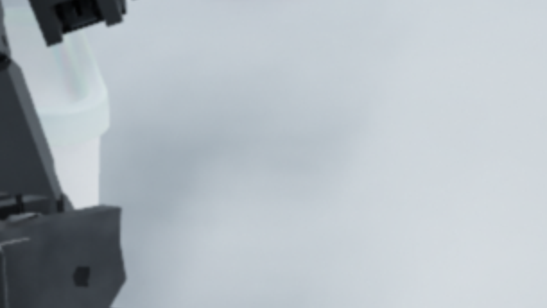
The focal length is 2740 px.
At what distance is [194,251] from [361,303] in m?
0.085

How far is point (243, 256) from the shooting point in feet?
3.930

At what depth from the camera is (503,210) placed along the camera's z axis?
4.097 ft

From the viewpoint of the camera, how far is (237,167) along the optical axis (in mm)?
1286

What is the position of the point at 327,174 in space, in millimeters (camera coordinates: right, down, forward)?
(25, 10, 1280)

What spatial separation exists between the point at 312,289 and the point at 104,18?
0.352m

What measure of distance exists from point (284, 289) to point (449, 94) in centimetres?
23.7

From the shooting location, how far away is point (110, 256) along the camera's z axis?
18.20 inches

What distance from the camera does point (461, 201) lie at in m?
1.257

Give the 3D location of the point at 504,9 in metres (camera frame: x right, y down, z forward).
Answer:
(0.125, -0.078, 1.485)

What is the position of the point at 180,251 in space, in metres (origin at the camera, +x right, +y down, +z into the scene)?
(-0.041, 0.043, 1.201)

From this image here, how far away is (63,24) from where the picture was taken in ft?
2.772

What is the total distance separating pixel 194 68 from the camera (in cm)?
139.7

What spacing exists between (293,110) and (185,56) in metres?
0.088

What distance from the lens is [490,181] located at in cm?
127.7

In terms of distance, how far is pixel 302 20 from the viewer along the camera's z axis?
4.801 ft
